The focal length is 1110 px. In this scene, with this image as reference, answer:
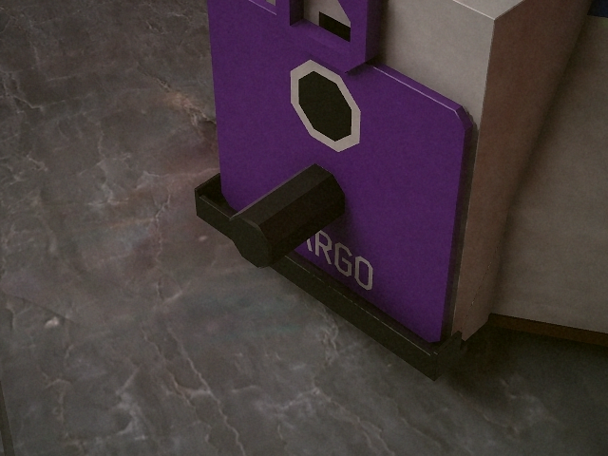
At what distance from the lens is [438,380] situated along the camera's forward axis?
0.45 m

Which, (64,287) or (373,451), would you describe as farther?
(64,287)

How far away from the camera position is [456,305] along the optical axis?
408 millimetres

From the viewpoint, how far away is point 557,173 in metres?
0.39

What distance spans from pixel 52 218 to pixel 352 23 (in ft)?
0.72

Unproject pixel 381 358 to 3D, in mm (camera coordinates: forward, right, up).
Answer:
(456, 32, -54)

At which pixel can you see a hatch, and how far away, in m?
(305,129), 0.411 m

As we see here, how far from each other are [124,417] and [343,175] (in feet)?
0.42

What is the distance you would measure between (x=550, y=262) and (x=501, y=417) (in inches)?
2.64

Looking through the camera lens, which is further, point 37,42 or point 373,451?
point 37,42

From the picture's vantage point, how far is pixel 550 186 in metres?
0.39

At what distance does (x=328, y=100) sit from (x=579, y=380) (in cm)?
15.9

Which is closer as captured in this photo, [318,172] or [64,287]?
[318,172]

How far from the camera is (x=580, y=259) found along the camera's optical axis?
408mm

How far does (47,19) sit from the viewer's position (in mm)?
640

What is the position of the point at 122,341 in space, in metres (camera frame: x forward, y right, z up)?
(0.463, -0.076, -0.048)

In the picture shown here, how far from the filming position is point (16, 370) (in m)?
0.45

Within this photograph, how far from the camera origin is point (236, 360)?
0.46 meters
